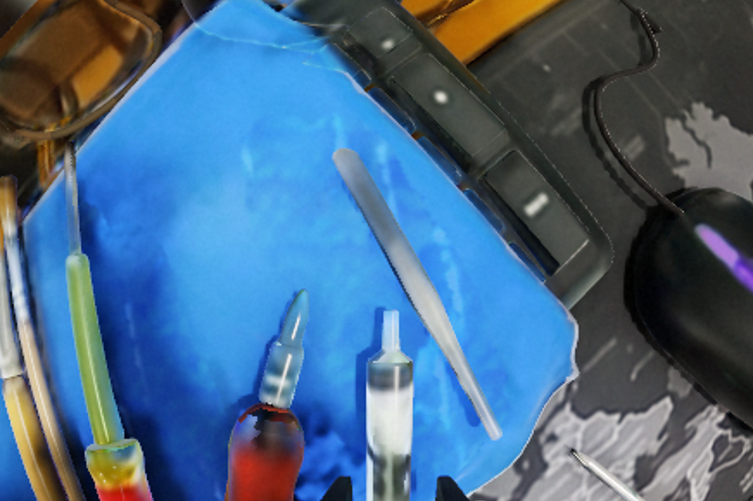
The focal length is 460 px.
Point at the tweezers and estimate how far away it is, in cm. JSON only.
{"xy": [425, 291], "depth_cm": 11.1}
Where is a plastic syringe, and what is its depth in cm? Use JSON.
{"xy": [398, 367], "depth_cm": 10.5}
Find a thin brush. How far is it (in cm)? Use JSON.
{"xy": [16, 275], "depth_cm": 10.1}
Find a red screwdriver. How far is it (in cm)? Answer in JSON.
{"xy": [251, 500], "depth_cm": 10.0}
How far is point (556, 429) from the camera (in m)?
0.148
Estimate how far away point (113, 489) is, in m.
0.104
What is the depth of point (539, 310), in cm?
11.9
